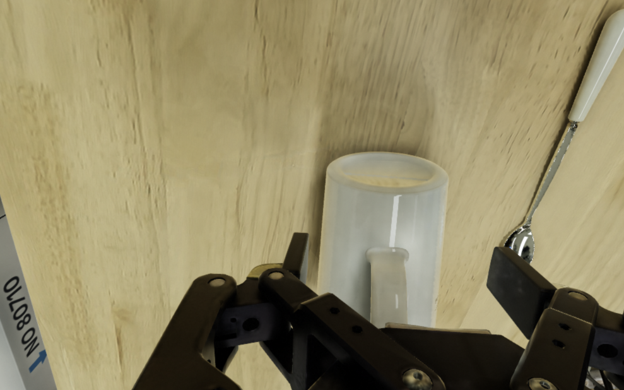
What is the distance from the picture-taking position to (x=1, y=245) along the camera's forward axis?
0.506 metres

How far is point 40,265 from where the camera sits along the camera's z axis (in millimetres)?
285

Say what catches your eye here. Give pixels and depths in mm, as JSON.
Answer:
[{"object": "spoon", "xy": [594, 82], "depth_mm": 182}]

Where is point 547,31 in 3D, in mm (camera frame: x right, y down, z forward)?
(134, -93, 180)

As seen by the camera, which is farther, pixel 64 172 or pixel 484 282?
pixel 484 282

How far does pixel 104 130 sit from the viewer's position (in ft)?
0.739

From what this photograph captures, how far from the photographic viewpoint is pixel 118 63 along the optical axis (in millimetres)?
204

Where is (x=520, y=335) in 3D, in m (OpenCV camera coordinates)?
(0.188, 0.126, 0.294)

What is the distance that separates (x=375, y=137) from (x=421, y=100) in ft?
0.118

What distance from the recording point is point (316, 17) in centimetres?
18.5

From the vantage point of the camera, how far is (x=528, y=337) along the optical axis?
12.1 centimetres

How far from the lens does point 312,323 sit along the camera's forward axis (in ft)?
0.284

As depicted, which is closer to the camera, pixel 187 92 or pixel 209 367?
pixel 209 367

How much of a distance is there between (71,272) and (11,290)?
0.373 metres

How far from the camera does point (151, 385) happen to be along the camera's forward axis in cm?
7.1

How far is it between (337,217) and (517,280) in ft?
0.283

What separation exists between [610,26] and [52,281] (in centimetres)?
43.1

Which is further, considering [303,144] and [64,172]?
[64,172]
